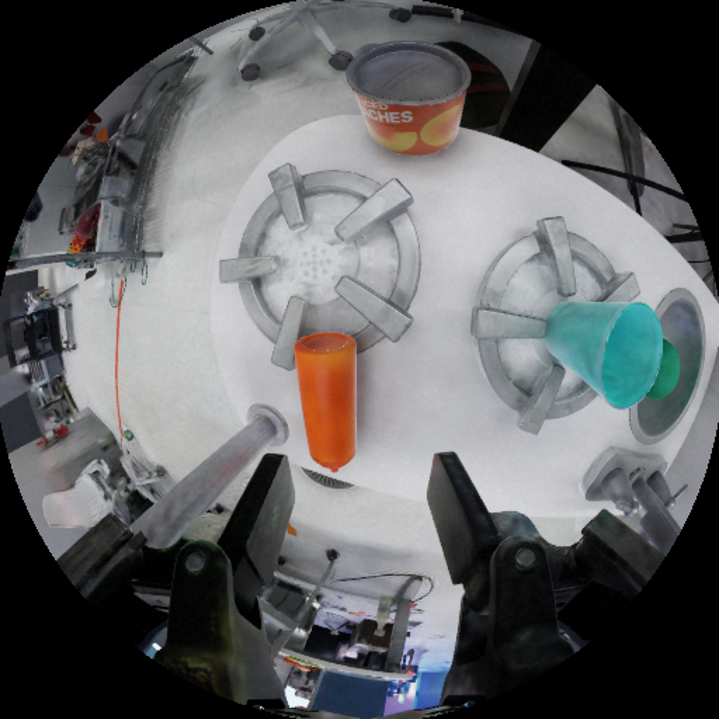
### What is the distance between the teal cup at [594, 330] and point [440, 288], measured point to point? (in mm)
96 millimeters

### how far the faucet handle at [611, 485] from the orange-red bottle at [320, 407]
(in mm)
266 millimeters

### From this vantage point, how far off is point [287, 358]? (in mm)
157 millimeters

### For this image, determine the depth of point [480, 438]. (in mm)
170 millimeters

